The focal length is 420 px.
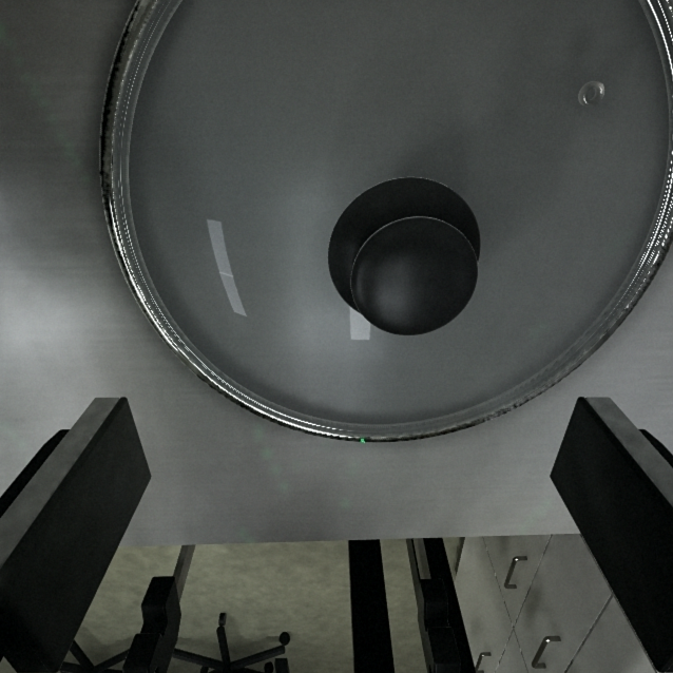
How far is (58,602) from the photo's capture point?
0.199 feet

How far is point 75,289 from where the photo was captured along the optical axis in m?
0.203

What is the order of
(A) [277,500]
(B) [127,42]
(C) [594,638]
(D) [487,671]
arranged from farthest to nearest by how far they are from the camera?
1. (D) [487,671]
2. (C) [594,638]
3. (A) [277,500]
4. (B) [127,42]

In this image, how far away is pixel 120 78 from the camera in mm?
149

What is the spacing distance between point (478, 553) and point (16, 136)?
5.693ft

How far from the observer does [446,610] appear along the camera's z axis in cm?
31.4

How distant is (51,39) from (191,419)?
0.599 ft

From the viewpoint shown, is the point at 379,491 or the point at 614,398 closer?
the point at 614,398

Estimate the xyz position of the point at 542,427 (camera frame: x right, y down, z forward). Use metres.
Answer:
(0.124, 0.055, 0.257)

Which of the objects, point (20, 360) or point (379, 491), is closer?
point (20, 360)

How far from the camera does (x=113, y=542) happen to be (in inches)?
2.97

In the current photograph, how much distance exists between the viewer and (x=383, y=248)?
0.136m

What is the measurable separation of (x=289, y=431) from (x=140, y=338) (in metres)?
0.099

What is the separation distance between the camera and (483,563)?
4.855 feet

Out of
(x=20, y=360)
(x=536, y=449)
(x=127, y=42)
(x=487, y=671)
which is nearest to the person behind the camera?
(x=127, y=42)

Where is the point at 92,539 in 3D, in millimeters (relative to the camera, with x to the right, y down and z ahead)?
(-40, 33, 69)

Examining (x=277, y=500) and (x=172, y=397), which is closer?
(x=172, y=397)

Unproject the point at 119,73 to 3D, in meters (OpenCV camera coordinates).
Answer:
(-0.076, -0.092, 0.149)

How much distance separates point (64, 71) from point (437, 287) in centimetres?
15.8

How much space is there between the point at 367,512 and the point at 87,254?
0.764ft

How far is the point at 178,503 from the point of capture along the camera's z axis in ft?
0.942

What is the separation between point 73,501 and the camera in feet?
0.210

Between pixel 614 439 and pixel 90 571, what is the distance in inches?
3.48
